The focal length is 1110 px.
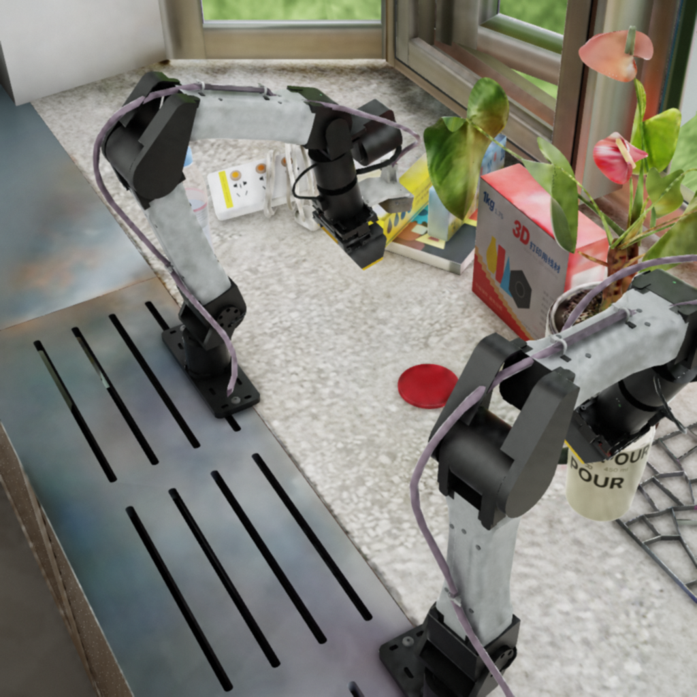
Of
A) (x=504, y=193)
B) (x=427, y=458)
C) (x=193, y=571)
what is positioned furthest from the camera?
(x=504, y=193)

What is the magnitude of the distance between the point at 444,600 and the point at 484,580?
0.076 metres

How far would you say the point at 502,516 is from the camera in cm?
92.6

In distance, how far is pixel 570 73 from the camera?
1.672 m

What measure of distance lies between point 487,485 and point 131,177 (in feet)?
1.978

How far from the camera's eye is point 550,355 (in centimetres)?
91.0

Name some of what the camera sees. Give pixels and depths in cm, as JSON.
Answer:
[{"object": "red round coaster", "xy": [425, 378], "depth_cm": 154.9}, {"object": "potted plant", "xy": [652, 154], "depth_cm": 131.4}, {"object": "dark grey lattice trivet", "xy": [646, 516], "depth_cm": 135.7}]

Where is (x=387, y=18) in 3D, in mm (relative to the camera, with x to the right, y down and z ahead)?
(74, -626, 2094)

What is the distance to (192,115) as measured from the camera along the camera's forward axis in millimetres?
1266

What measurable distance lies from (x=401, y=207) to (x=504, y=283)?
18.7cm

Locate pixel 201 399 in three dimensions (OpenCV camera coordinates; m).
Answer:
(-0.204, 0.070, 1.534)

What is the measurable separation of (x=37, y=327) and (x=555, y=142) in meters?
0.857

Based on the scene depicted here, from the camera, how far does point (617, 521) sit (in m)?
1.354

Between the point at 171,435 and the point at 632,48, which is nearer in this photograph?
the point at 632,48

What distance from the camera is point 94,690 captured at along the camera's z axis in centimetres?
206.8

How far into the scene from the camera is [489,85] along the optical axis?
1.493 metres

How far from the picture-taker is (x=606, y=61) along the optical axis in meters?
1.243

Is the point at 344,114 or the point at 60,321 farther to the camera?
the point at 60,321
